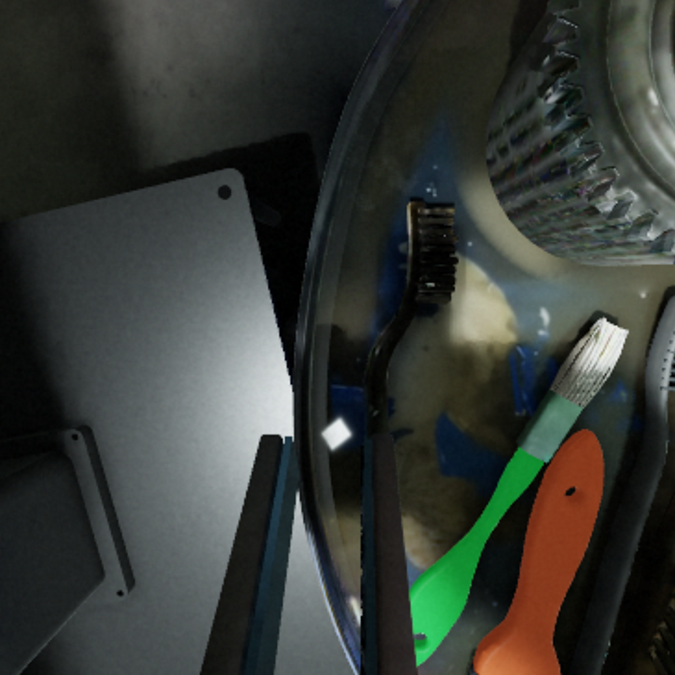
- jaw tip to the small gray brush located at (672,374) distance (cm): 13.6
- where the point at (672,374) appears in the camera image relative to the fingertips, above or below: above
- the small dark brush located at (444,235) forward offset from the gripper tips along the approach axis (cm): 7.0
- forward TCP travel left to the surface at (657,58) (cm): 3.3
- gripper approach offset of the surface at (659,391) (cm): 3.5
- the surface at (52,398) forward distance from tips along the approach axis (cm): 17.4
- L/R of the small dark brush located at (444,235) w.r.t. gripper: right
